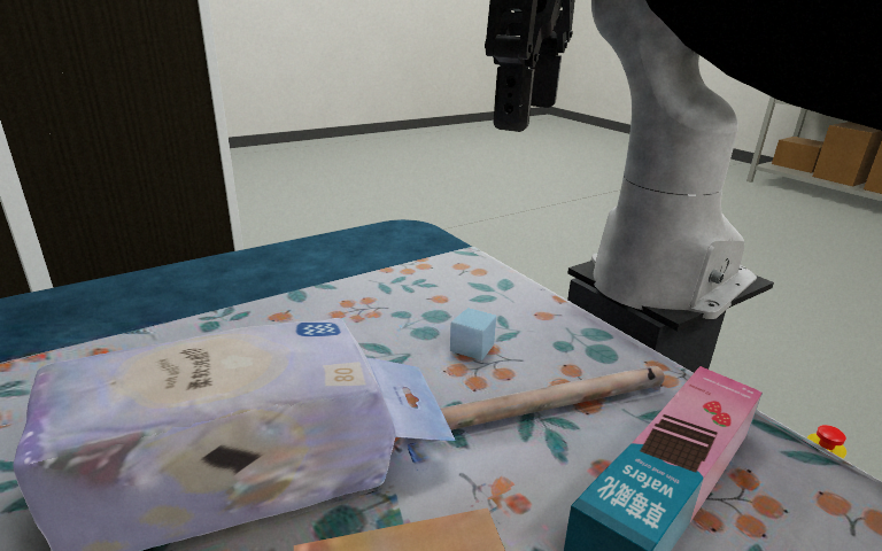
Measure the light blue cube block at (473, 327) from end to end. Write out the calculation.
Physical size ≈ 4.9 cm
Edges: (466, 355), (478, 310)
Size in the image = √((478 - 466)² + (355 - 310)²) = 47 px
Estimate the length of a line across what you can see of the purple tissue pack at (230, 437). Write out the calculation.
Physical size ≈ 13.4 cm
Edges: (211, 334), (246, 522)
Size in the image = √((246 - 211)² + (522 - 334)²) = 191 px
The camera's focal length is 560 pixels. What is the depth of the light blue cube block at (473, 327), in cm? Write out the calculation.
Distance from the camera = focal length × physical size / size in the image = 560 × 4.9 / 47 = 58.4 cm
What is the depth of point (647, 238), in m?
0.641
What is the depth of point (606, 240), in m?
0.709
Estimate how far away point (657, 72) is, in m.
0.582
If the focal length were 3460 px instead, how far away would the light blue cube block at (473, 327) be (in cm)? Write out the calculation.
Distance from the camera = focal length × physical size / size in the image = 3460 × 4.9 / 47 = 360.7 cm
